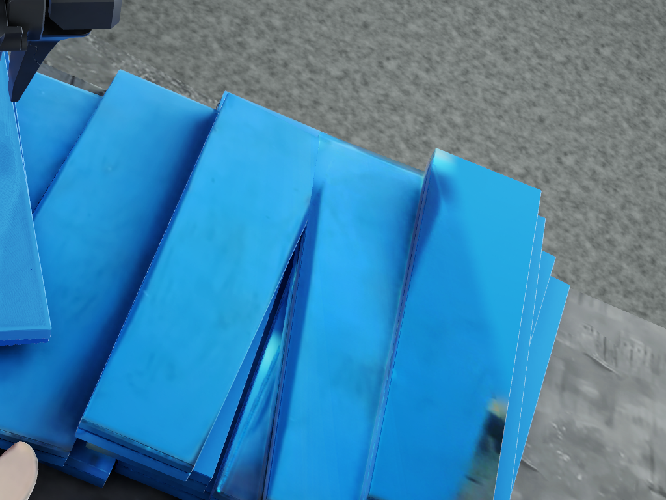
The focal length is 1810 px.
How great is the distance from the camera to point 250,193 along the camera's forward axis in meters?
1.096

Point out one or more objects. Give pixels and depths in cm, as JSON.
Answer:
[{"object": "plain blue strip", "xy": [345, 331], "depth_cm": 105.2}]

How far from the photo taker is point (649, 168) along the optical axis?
2.439 metres

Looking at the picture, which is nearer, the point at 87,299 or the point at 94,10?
the point at 94,10

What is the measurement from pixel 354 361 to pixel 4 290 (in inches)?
8.08

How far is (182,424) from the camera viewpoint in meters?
0.961

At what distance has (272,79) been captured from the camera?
226.6 centimetres

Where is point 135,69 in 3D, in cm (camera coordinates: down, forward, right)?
(-21.8, 218.1, -23.8)

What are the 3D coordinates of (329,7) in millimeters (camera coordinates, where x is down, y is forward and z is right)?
(-322, 2403, -5)

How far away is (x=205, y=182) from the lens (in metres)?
1.087

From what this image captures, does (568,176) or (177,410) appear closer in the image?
(177,410)

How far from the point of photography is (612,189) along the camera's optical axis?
2.379 metres

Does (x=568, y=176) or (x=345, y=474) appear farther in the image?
(x=568, y=176)

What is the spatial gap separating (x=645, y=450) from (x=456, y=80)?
1306 millimetres

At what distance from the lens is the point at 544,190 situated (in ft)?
7.629

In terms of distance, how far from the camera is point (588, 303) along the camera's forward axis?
1.219m

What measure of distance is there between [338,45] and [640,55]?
1.649ft

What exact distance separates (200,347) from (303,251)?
0.111 metres
